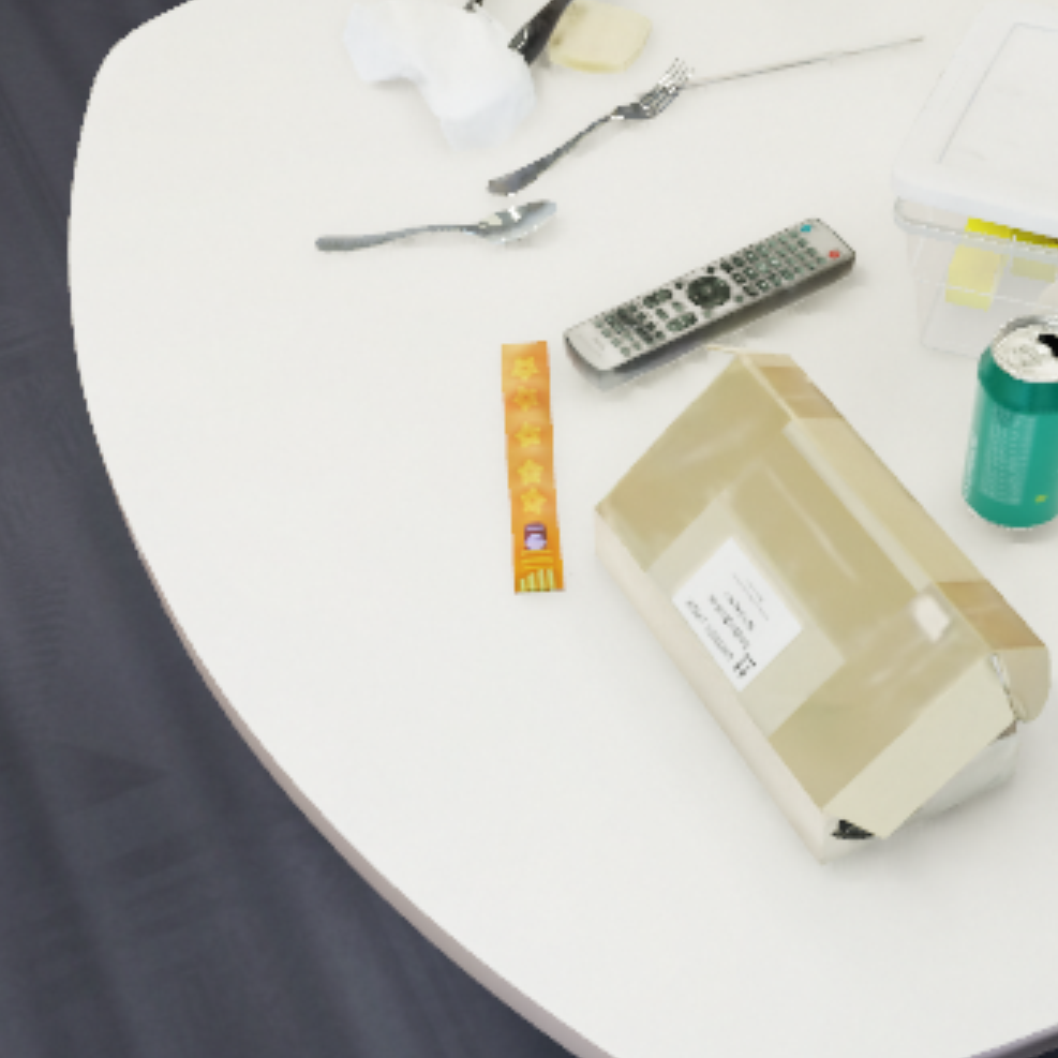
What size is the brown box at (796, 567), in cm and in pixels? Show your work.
True size ≈ 27.3 cm
Edges: (684, 412), (964, 800)
Size in the image = √((964 − 684)² + (800 − 412)²) = 478 px
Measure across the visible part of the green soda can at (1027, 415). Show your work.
True size ≈ 12.5 cm
Edges: (1005, 527), (1047, 315)
Size in the image = √((1047 − 1005)² + (527 − 315)²) = 216 px
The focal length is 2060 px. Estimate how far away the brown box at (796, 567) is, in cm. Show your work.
Distance from the camera = focal length × true size ÷ size in the image = 2060 × 27.3 ÷ 478 = 117.7 cm
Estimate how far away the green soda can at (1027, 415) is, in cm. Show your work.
Distance from the camera = focal length × true size ÷ size in the image = 2060 × 12.5 ÷ 216 = 119.2 cm
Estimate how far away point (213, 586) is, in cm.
125.9
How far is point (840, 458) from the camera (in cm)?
112.1
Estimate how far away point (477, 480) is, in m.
1.294
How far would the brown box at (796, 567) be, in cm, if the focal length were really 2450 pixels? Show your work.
Distance from the camera = focal length × true size ÷ size in the image = 2450 × 27.3 ÷ 478 = 139.9 cm
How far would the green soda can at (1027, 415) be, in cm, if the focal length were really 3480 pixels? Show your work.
Distance from the camera = focal length × true size ÷ size in the image = 3480 × 12.5 ÷ 216 = 201.4 cm
